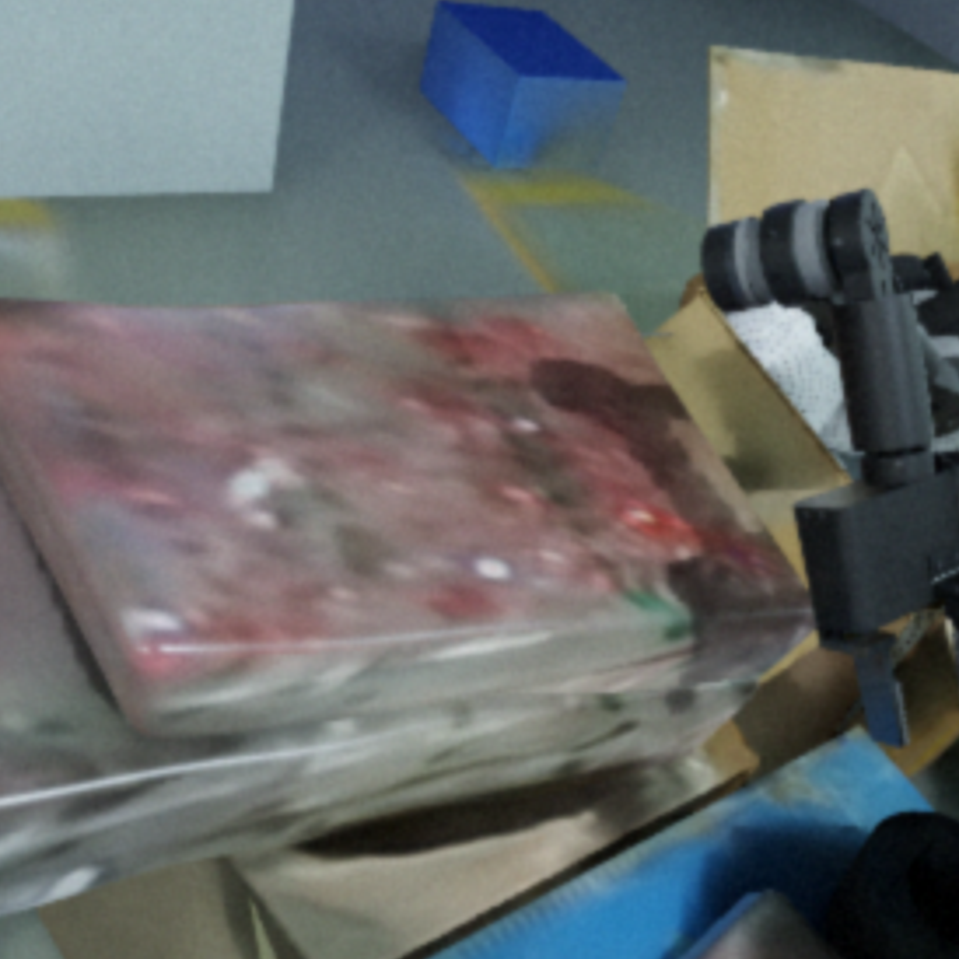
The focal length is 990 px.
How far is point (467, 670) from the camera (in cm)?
61.3
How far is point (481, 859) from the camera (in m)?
0.684
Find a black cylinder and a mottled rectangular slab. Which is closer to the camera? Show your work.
Black cylinder: pixel (915, 873), depth ~ 66.6 cm
Mottled rectangular slab: pixel (187, 519), depth ~ 58.2 cm
Comparison: 58.2 < 66.6
Closer to the camera: mottled rectangular slab
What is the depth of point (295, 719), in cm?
58.4
